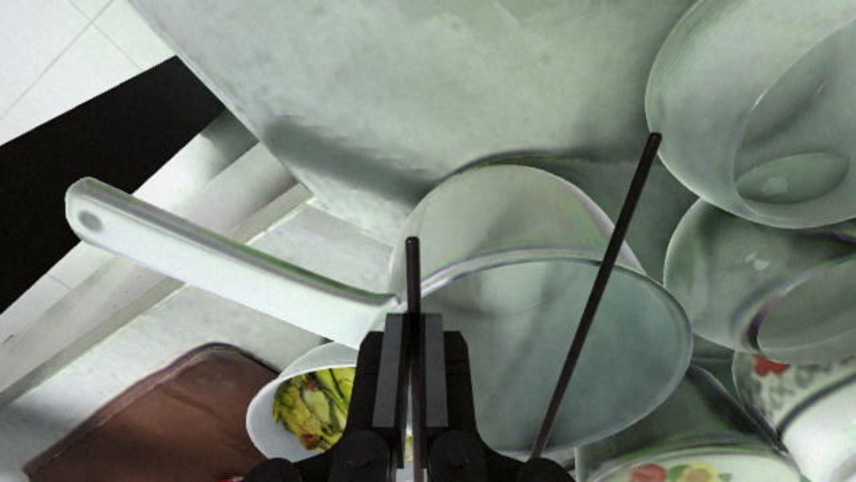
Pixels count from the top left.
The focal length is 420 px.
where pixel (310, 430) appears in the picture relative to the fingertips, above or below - Below.
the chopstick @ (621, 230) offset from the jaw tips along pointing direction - 36 mm.
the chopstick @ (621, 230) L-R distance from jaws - Right by 71 mm.
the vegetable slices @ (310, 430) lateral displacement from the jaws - Left by 82 mm.
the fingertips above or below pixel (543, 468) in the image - Above.
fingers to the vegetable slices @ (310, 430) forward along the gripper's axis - 75 mm.
